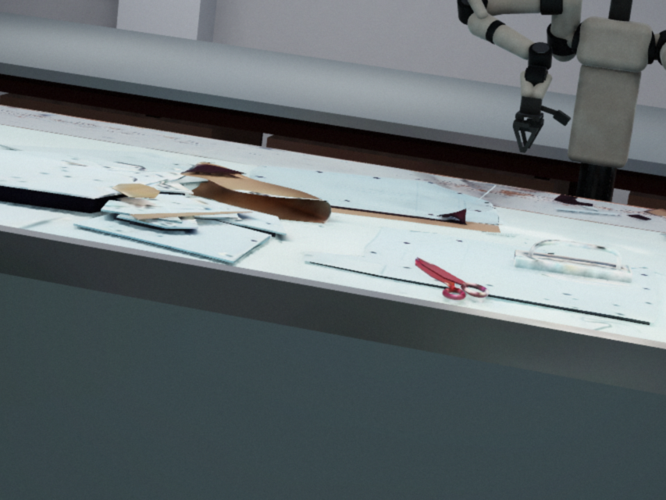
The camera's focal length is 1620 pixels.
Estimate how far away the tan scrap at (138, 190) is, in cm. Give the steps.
Real span ≈ 10.3 cm
Endpoints: (114, 189), (159, 191)
Span in pixels = √((159 − 114)² + (191 − 189)²) = 45 px
Depth = focal length × real span ÷ span in pixels = 1620 × 10.3 ÷ 45 = 370.8 cm
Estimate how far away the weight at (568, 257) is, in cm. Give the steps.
Real span ≈ 25.6 cm
Endpoints: (515, 250), (629, 266)
Span in pixels = √((629 − 515)² + (266 − 250)²) = 115 px
Depth = focal length × real span ÷ span in pixels = 1620 × 25.6 ÷ 115 = 360.6 cm
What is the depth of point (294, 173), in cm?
435.7
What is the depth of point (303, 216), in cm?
384.7
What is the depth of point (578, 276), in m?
3.562
